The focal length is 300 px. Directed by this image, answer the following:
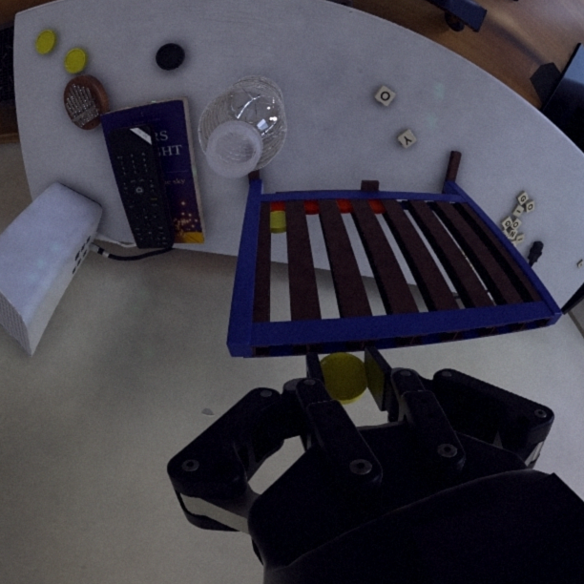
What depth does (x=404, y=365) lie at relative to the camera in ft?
1.42

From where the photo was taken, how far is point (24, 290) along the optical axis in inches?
8.40

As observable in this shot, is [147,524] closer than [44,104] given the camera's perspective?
Yes

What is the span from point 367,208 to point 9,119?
4.546ft

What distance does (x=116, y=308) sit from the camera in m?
0.37

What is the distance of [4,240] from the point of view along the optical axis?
0.21 metres

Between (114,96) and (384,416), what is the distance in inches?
20.87

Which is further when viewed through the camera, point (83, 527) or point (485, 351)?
point (485, 351)

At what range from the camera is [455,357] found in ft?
1.56

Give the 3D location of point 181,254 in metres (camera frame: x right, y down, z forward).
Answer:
(-0.189, -0.065, 0.481)

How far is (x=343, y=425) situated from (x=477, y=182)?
0.42 meters

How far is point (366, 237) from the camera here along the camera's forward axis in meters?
0.25

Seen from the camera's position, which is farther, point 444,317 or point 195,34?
point 195,34

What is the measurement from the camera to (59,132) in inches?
10.39

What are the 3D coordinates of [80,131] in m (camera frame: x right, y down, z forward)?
(-0.269, -0.207, 0.271)

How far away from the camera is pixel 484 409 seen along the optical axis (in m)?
0.09

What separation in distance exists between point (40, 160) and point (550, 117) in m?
1.56

